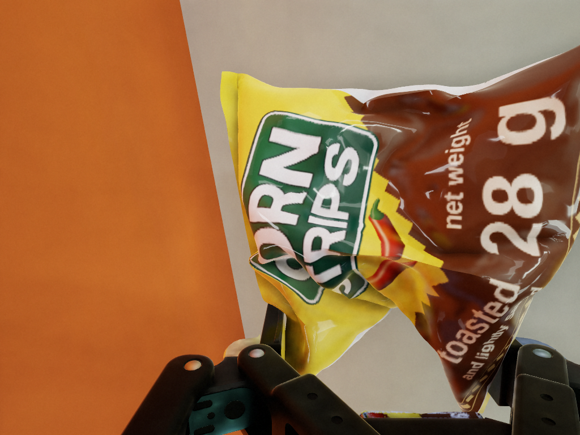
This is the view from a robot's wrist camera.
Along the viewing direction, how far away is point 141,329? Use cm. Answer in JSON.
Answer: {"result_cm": 19}
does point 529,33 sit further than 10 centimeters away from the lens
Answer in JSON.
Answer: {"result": true}
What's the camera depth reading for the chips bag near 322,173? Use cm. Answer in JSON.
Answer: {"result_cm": 12}
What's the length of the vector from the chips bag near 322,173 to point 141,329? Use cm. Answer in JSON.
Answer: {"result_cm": 13}
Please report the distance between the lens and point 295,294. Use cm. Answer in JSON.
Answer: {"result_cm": 12}
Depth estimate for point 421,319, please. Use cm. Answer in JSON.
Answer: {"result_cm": 12}
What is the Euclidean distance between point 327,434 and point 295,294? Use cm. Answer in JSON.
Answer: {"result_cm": 5}
